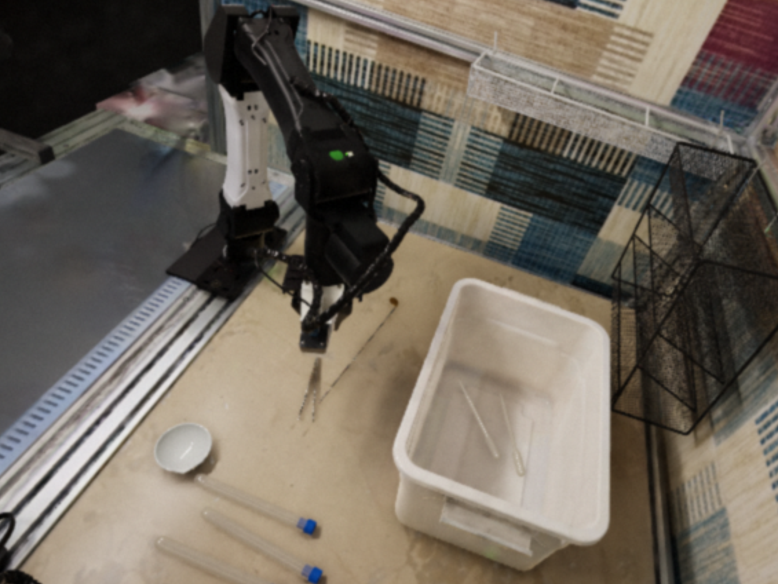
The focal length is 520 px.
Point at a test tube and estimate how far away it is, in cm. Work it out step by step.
Position in the image: (277, 511)
Edge pixels: (195, 477), (305, 525)
Size in the image = sqrt((305 - 195)^2 + (525 - 477)^2) = 120 px
Physical size: about 14.8 cm
Depth = focal length * physical size / size in the image = 520 * 14.8 / 120 = 64.1 cm
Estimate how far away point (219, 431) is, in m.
0.694
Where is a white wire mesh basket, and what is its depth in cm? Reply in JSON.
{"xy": [613, 134], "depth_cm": 88.0}
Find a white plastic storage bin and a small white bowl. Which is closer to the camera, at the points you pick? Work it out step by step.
White plastic storage bin: at (501, 324), depth: about 79.1 cm
Small white bowl: at (194, 441), depth: about 67.2 cm
Compare the depths: 67.2 < 79.1
Closer to the camera: small white bowl
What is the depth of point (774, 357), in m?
0.671
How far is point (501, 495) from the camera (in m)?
0.707
